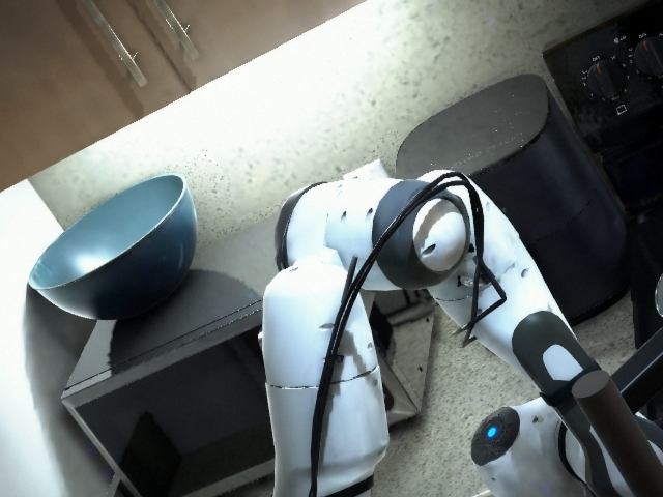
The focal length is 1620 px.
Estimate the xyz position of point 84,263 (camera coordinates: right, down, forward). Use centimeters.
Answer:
(-40.6, 2.5, 265.4)

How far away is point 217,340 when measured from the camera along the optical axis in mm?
2329

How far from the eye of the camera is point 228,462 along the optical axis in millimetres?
2432

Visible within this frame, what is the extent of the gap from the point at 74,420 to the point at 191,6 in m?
0.710

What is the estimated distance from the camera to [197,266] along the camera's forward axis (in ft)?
8.463

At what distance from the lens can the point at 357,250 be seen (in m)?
1.525

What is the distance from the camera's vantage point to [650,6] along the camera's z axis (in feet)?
7.529

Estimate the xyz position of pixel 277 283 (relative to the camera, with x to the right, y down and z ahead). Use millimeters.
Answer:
(-51, 33, 1520)

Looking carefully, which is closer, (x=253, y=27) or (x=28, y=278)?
(x=253, y=27)

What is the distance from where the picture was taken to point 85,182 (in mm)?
2670

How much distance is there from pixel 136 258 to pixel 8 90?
32.3 centimetres

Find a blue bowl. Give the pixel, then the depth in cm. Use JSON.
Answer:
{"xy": [149, 240], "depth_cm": 242.0}

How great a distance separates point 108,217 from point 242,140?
270 mm

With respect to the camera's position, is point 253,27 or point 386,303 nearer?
point 253,27

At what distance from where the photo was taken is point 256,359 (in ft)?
7.661

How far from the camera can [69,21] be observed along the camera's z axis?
86.74 inches

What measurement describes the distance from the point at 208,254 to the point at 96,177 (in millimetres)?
236

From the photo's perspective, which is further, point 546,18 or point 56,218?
point 56,218
